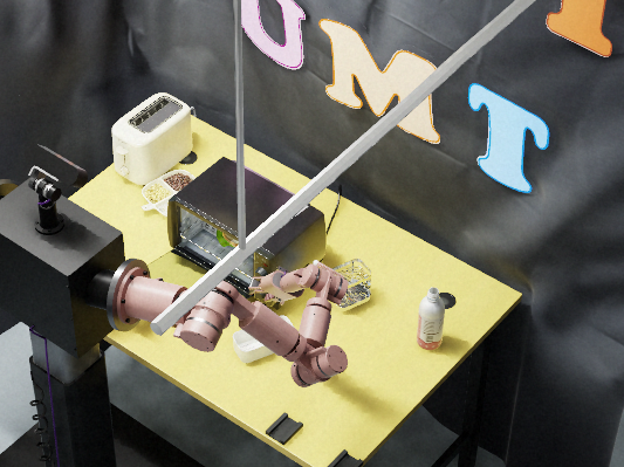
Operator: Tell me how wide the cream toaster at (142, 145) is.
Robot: ~0.27 metres
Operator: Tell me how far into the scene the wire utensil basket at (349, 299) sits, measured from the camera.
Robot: ~4.51 metres
